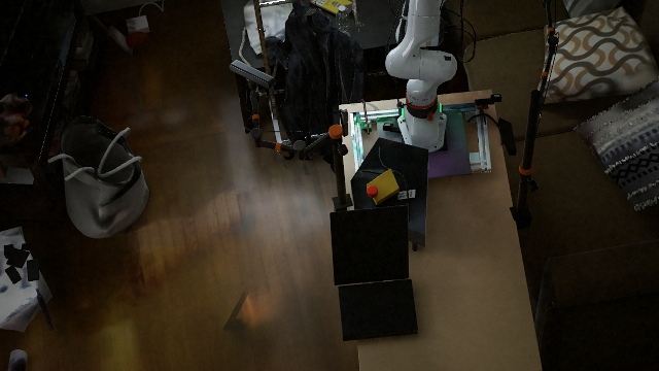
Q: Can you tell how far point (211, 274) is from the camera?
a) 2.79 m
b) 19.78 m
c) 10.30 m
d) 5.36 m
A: d
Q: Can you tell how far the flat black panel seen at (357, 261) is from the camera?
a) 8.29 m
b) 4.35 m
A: b
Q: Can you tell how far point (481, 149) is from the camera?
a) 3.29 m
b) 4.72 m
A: b
